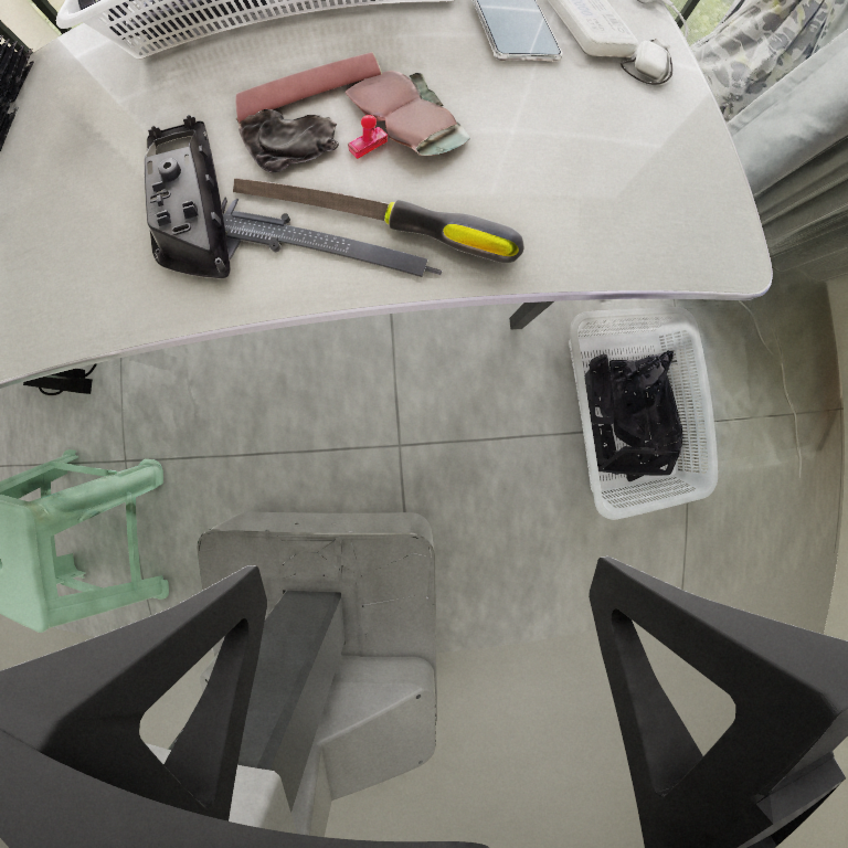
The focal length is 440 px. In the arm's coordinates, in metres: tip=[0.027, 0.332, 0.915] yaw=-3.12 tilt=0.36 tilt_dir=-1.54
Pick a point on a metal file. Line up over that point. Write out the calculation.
Metal file: pixel (487, 243)
Spot straight below the gripper: (417, 436)
Gap right in the picture ~ 0.053 m
Gap up in the picture ~ 0.180 m
Picture right, in the arm's axes = (cos(yaw), sin(yaw)) = (cos(-3.12), sin(-3.12)) = (-1.000, -0.022)
Picture up, in the arm's axes = (-sin(yaw), cos(yaw)) = (0.022, -1.000)
Move = gap right * picture right + gap up * picture up = 0.053 * (-1.000, -0.022) + 0.180 * (0.022, -1.000) = (-0.049, -0.181) m
New position = tip + move = (0.027, 0.332) + (-0.049, -0.181) = (-0.022, 0.151) m
Distance to move = sqrt((-0.049)**2 + (-0.181)**2) = 0.188 m
Lined up already (within 0.02 m)? 0.188 >= 0.02, so no
